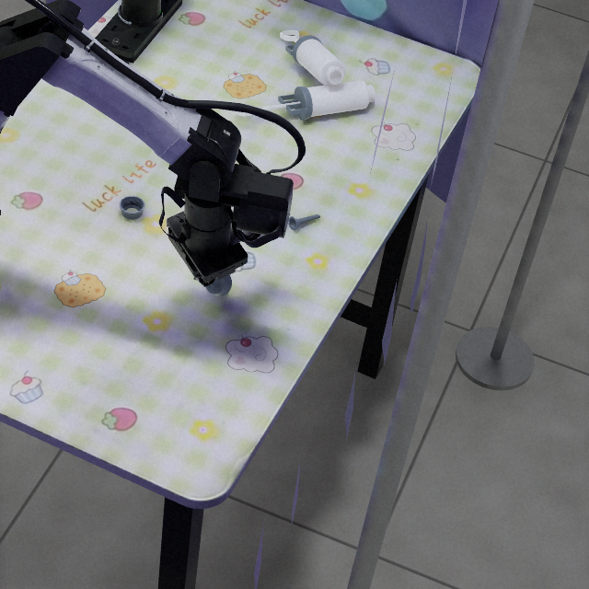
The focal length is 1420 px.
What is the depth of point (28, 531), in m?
2.49
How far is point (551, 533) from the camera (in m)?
2.61
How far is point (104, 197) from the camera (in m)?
2.02
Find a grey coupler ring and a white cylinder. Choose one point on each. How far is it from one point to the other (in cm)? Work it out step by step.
Grey coupler ring: at (130, 202), depth: about 200.6 cm
White cylinder: at (312, 101), depth: about 215.4 cm
Offset across the image: about 30.6 cm
Depth offset = 215.4 - 200.6 = 14.8 cm
Straight-line distance = sqrt(offset across the image^2 + depth offset^2) = sqrt(30.6^2 + 14.8^2) = 34.0 cm
